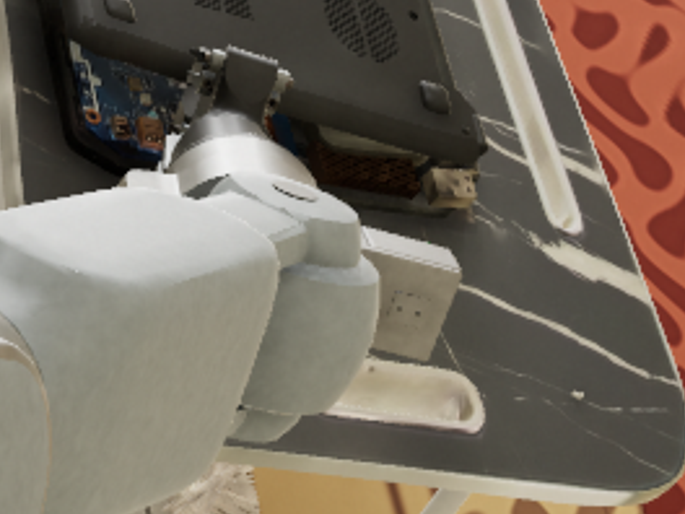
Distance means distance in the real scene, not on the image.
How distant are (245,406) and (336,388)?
0.036 m

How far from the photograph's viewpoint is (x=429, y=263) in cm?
116.7

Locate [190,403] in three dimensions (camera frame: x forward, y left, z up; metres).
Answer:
(0.962, 0.052, -0.050)

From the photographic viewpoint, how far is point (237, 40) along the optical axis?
140.0cm

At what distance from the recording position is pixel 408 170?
1.478 metres

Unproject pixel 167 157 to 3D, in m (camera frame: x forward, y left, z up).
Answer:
(1.299, 0.081, 0.046)

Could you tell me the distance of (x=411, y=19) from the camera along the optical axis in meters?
1.496

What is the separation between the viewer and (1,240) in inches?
35.24

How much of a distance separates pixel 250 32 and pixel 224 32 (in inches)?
0.69

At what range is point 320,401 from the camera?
108.3cm

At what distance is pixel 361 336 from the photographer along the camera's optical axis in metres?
1.082

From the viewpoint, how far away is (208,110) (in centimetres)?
125.2

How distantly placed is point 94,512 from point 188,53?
1.589ft

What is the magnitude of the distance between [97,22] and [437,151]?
206 mm

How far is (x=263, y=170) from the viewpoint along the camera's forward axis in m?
1.141

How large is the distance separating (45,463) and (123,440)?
0.119m

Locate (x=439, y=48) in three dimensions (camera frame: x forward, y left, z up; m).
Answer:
(1.551, -0.053, 0.114)
